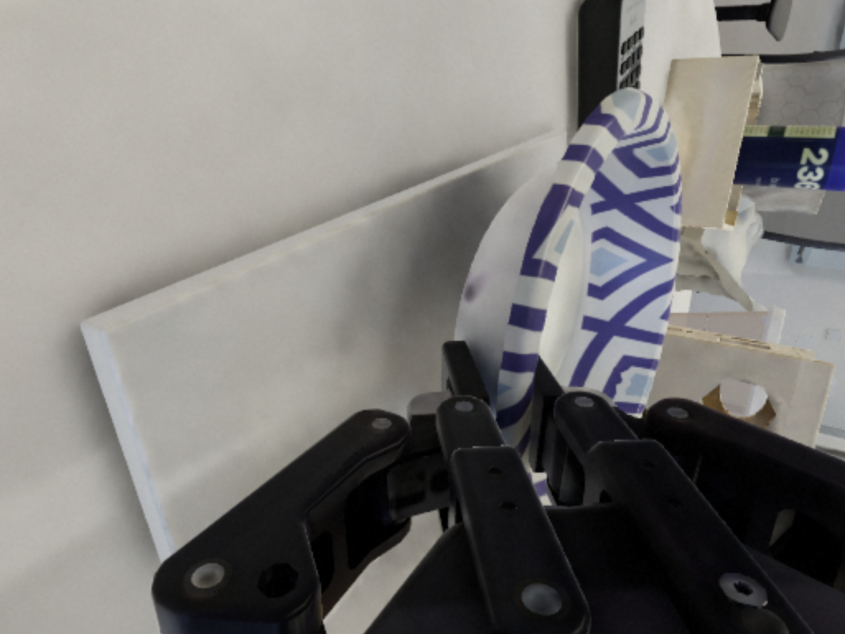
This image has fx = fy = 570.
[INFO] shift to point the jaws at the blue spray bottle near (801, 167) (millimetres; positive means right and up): +321, +25
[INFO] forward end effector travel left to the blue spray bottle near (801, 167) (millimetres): 309
